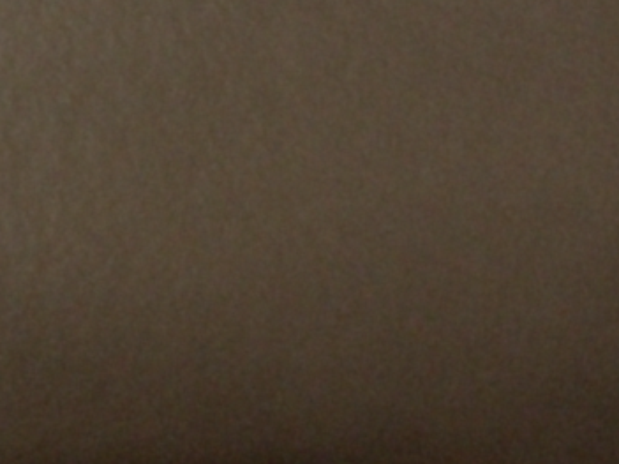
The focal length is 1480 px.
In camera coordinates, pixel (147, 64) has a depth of 7.8 cm.
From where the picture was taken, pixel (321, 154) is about 8.0 cm away.
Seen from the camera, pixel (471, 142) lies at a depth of 8.1 cm.
